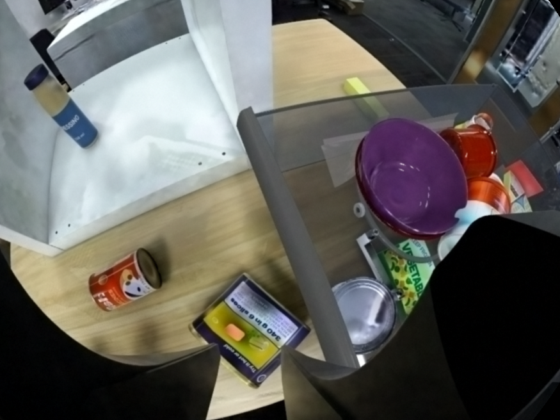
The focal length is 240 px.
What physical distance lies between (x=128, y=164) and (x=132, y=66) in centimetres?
27.1

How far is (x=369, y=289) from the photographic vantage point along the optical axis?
0.236m

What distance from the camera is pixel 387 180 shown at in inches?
12.31

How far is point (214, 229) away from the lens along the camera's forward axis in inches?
11.57

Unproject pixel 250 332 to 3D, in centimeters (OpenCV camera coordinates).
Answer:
(-2.6, 11.6, 20.4)

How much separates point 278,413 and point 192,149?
1089 mm

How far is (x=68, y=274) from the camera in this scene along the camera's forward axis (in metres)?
0.257

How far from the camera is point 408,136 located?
294 mm

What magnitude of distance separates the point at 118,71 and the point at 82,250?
14.82 inches

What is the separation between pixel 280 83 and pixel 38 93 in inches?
15.60

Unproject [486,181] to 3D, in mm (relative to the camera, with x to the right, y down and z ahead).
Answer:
(278, -34, 235)

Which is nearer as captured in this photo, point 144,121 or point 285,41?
point 144,121

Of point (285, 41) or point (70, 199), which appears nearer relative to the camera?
point (70, 199)

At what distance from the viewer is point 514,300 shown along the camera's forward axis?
0.36 inches

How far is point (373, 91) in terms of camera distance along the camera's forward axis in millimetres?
393

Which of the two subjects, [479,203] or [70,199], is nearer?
[479,203]

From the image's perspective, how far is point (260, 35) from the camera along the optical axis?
14.7 cm
